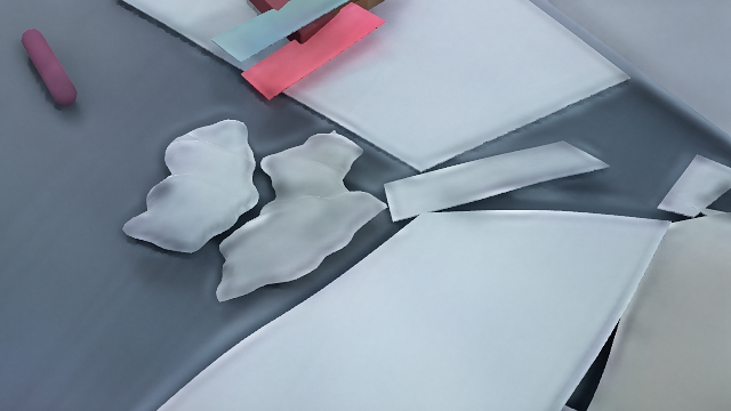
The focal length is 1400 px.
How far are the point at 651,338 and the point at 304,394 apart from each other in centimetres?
11.5

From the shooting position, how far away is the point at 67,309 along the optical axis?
46.3 centimetres

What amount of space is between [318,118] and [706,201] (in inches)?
6.43

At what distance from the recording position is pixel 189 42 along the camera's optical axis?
645mm

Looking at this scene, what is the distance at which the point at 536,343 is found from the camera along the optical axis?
437mm

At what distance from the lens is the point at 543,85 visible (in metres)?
0.62

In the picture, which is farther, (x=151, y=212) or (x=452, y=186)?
(x=452, y=186)

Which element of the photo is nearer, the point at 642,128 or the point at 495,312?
the point at 495,312

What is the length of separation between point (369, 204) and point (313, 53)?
133 mm

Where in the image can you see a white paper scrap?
(194,161)

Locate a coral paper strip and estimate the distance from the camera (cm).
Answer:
(306, 62), 61.5 cm

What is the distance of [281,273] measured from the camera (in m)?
0.47

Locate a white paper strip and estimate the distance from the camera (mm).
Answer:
(495,172), 546 mm

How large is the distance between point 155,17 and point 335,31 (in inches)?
3.50

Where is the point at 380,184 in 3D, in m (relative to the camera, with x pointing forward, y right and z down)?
(0.542, 0.006, -0.008)

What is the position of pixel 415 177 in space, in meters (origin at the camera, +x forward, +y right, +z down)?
(0.541, 0.019, -0.011)

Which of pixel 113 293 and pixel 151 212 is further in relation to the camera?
pixel 151 212

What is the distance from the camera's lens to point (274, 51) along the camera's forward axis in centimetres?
63.4

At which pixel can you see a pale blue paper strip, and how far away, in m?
(238, 48), 0.611 m

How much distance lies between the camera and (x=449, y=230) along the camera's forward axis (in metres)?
0.50

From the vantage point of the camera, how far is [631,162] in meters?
0.56
